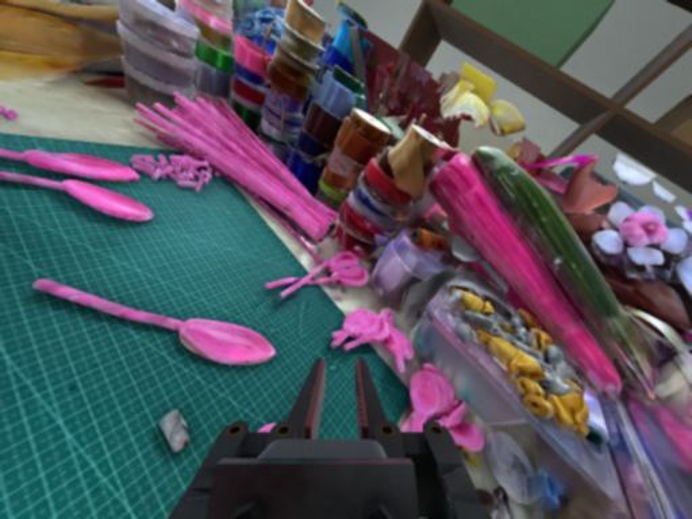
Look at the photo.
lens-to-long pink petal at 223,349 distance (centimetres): 17.7
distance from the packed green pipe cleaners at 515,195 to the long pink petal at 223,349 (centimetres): 34.7
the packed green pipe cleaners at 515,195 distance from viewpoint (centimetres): 26.4
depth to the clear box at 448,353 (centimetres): 26.4
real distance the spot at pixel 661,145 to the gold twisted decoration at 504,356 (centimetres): 120.7
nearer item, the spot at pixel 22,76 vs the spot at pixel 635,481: spot at pixel 635,481
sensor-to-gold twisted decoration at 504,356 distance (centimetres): 21.9
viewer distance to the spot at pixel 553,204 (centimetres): 26.0
